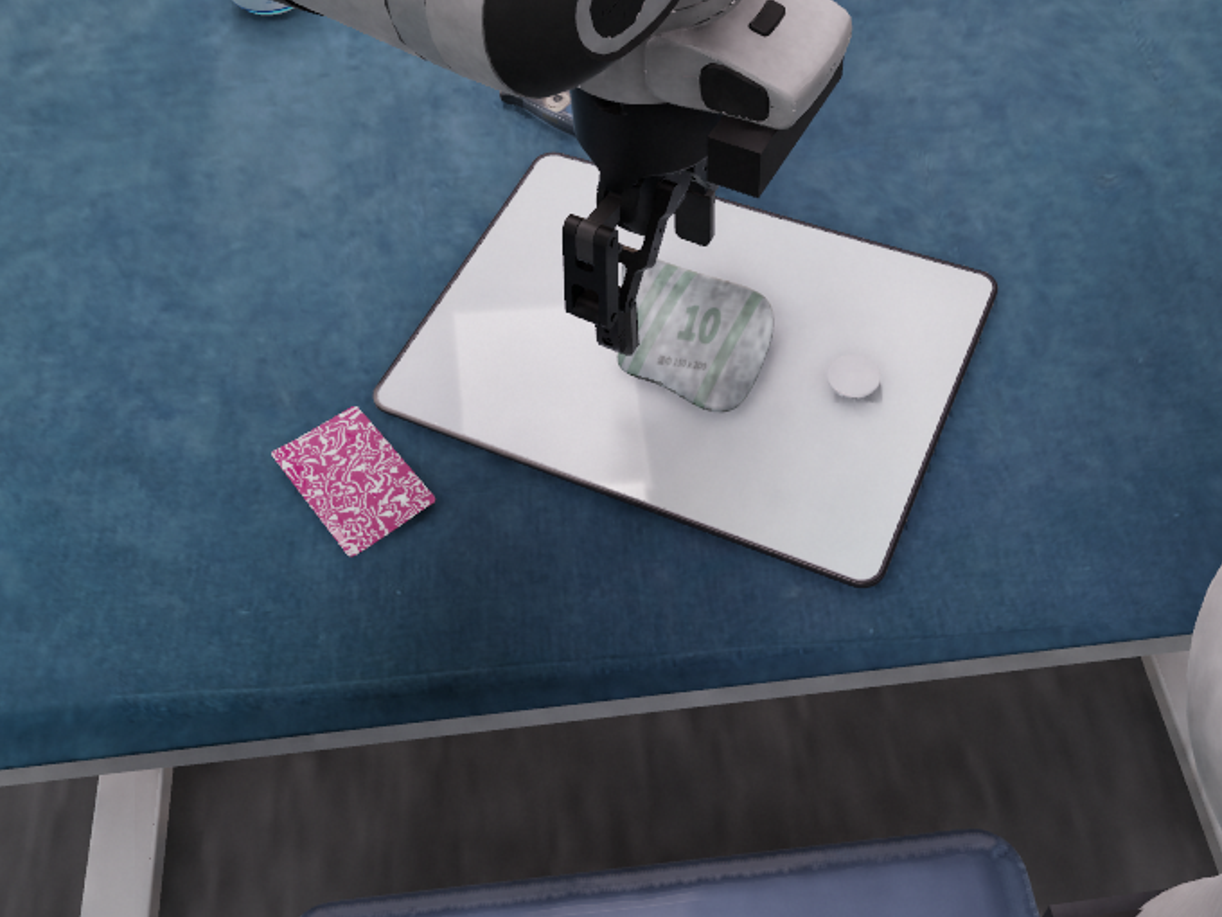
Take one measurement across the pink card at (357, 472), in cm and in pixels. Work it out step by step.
Physical span ~ 5.5 cm
Edges: (311, 508), (391, 447)
Span in the image = sqrt((391 - 311)**2 + (508 - 447)**2) = 101 px
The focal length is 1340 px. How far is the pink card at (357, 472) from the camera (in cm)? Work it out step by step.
Distance = focal length * physical span / span in the image = 1340 * 5.5 / 101 = 73.0 cm
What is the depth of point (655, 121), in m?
0.597
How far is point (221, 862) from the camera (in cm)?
138.3
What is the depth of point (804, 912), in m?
1.059
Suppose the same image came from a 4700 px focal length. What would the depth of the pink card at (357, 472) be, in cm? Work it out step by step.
Distance = focal length * physical span / span in the image = 4700 * 5.5 / 101 = 255.9 cm
